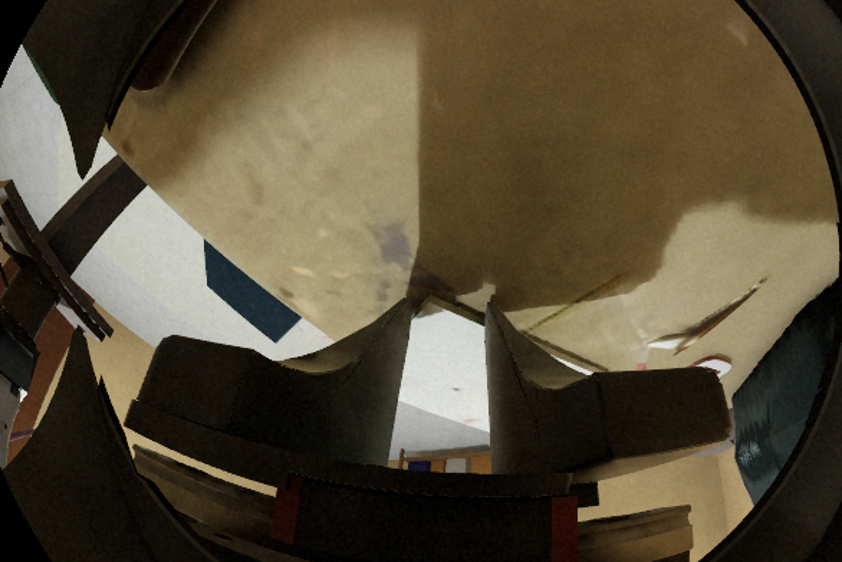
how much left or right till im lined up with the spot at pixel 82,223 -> left 42.2 cm
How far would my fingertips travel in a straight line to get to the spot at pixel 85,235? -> 43.0 cm
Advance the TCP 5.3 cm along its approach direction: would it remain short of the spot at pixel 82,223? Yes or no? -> yes
